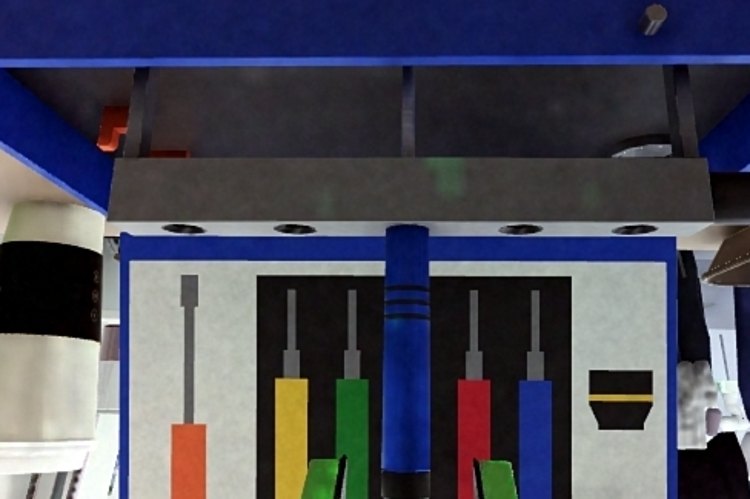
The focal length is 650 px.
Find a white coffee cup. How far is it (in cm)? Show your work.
Position in the image: (23, 349)
Edge pixels: (15, 442), (30, 199)
Span in the image = sqrt((30 - 15)**2 + (442 - 199)**2) = 243 px
Physical span ~ 15.6 cm
Depth = focal length * physical span / span in the image = 650 * 15.6 / 243 = 41.7 cm
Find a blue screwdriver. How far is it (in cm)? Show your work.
Position in the image: (412, 487)
Edge pixels: (383, 363), (430, 363)
Span in the image = 430 - 383 = 47 px
Physical span ~ 1.3 cm
Depth = focal length * physical span / span in the image = 650 * 1.3 / 47 = 18.0 cm
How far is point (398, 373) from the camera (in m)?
0.177
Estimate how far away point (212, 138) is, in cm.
32.0
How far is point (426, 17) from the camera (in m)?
0.197
